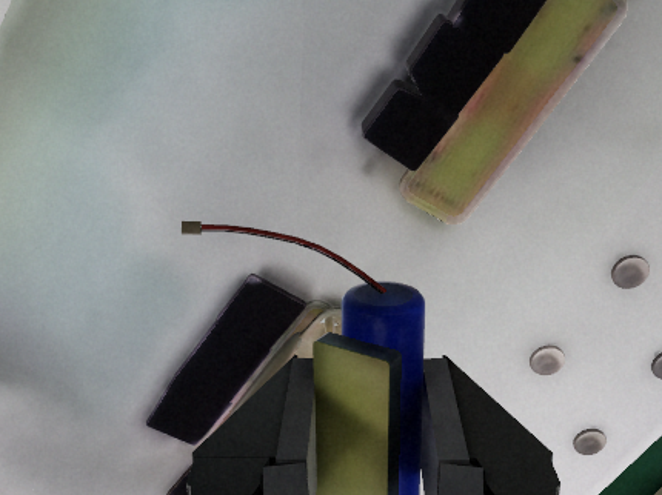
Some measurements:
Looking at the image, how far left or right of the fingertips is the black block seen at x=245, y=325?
4.8 centimeters to the left to line up with the black block seen at x=245, y=325.
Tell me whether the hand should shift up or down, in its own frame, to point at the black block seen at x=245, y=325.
For pointing at the black block seen at x=245, y=325, the required vertical shift in the tool frame is down.
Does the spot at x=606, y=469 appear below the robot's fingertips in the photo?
Yes.
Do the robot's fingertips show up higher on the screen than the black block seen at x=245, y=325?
No.
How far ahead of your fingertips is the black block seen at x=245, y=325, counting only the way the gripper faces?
Close to 10.0 centimeters.
